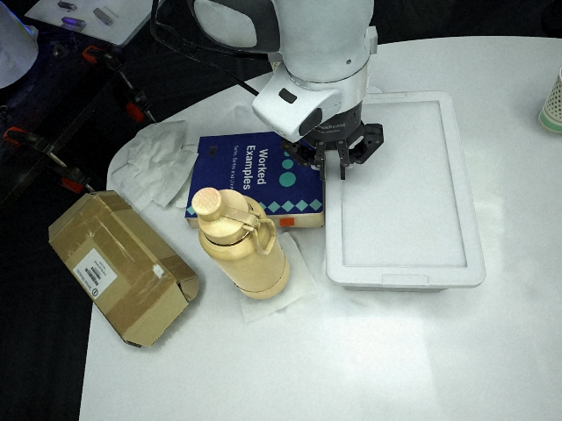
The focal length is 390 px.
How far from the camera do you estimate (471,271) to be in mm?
489

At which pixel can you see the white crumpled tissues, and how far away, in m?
(152, 140), 0.826 m

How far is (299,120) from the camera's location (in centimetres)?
38.1

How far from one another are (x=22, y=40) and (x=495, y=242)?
2.953 ft

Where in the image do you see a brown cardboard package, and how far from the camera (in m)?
(91, 226), 0.683 m

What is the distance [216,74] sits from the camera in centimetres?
193.3

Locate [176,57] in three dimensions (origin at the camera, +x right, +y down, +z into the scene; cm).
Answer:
(-54.6, -80.4, 203.2)

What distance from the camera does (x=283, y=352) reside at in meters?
0.60

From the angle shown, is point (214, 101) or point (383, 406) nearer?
point (383, 406)

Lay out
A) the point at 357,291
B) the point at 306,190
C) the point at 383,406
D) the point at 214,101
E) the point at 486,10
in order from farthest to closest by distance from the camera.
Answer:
the point at 486,10 > the point at 214,101 > the point at 306,190 > the point at 357,291 > the point at 383,406

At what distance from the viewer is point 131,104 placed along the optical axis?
2.874 feet

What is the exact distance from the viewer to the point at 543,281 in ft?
1.93

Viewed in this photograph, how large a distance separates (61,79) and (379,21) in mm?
1659

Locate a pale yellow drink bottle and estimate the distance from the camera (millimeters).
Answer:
(244, 261), 475 millimeters

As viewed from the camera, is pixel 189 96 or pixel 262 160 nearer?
pixel 262 160

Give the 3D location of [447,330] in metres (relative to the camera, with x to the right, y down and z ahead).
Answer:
(0.248, 0.179, 0.578)

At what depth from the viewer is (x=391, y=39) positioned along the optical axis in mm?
1869

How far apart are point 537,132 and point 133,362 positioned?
810 millimetres

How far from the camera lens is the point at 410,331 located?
0.58 m

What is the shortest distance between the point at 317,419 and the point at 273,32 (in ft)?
1.65
